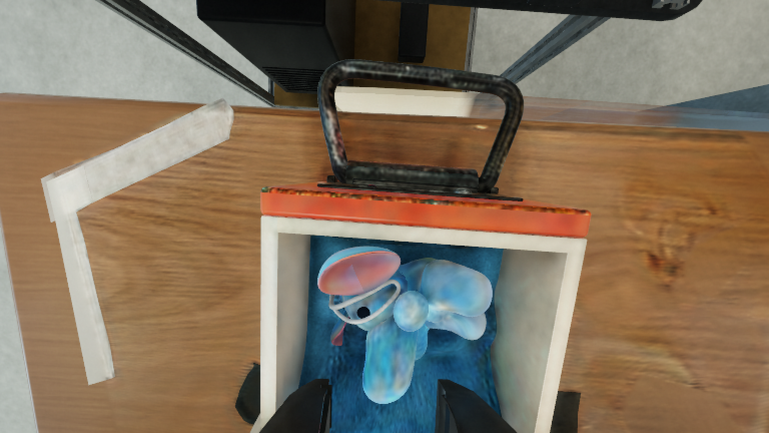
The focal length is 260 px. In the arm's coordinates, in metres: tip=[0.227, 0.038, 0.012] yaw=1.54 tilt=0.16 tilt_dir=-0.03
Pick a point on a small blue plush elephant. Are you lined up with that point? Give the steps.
Small blue plush elephant: pixel (392, 294)
Spot straight below the gripper: (384, 384)
Error right in the picture ≈ 0.002 m
Error up in the picture ≈ 0.024 m
Picture right, in the arm's axes = (cos(yaw), sin(yaw)) = (cos(1.54), sin(1.54)) = (0.031, 1.000)
Picture up, in the arm's axes = (-sin(yaw), cos(yaw)) = (-1.000, 0.031)
Move = error right * picture right + error up * picture up = 0.002 * (0.031, 1.000) + 0.024 * (-1.000, 0.031) = (-0.024, 0.003) m
Goal = tip + move = (0.227, 0.038) + (-0.024, 0.003) = (0.203, 0.041) m
Length of the move = sqrt((-0.024)^2 + 0.003^2) = 0.024 m
Lined up (within 0.02 m)? 0.024 >= 0.02, so no
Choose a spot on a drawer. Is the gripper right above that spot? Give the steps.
Drawer: pixel (534, 376)
Spot straight below the gripper: (384, 384)
Error right in the picture ≈ 0.059 m
Error up in the picture ≈ -0.007 m, after correcting for the viewing angle (in raw pixels, the point is above the landing spot)
Picture right, in the arm's axes = (cos(yaw), sin(yaw)) = (cos(1.54), sin(1.54)) = (0.031, 1.000)
Picture up, in the arm's axes = (-sin(yaw), cos(yaw)) = (-1.000, 0.031)
Move = error right * picture right + error up * picture up = 0.059 * (0.031, 1.000) + (-0.007) * (-1.000, 0.031) = (0.009, 0.059) m
Goal = tip + move = (0.227, 0.038) + (0.009, 0.059) = (0.236, 0.097) m
Length of the move = sqrt(0.009^2 + 0.059^2) = 0.060 m
Lined up (within 0.02 m)? 0.060 >= 0.02, so no
